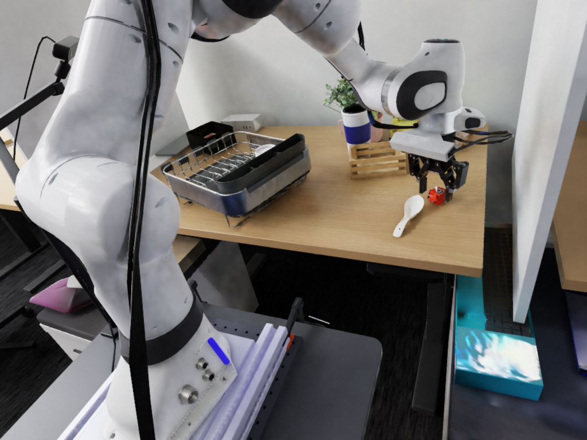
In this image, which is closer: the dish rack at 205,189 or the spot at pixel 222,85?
dish rack at 205,189

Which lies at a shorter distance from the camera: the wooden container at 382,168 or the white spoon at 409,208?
white spoon

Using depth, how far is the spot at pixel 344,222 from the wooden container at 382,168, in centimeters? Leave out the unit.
23.9

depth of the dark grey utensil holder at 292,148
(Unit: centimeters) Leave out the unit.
96.9

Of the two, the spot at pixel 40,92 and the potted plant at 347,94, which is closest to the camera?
spot at pixel 40,92

